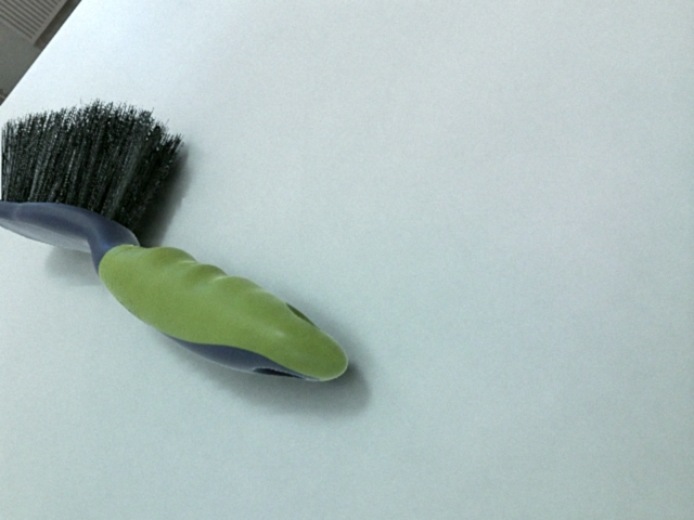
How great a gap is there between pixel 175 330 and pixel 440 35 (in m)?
0.141

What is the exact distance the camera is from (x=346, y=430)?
0.124 meters

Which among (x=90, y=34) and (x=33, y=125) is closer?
(x=33, y=125)

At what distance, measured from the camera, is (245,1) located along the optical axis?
11.04 inches

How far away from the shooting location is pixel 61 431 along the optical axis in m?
0.202

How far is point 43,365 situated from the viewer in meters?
0.236

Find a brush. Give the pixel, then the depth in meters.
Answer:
[248, 325], 0.120 meters

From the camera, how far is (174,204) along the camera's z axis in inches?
8.97

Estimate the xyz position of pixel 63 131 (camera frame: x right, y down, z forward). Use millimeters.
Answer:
(-157, -71, 248)

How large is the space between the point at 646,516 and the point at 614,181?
2.88 inches

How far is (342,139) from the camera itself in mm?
175

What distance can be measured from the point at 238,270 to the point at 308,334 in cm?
7.2

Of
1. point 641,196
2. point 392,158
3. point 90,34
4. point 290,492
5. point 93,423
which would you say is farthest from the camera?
point 90,34

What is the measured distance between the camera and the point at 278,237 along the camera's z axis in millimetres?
172

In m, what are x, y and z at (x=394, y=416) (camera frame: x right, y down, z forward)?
(0.012, 0.041, 0.118)

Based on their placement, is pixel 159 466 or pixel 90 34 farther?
pixel 90 34

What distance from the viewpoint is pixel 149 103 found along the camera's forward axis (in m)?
0.302
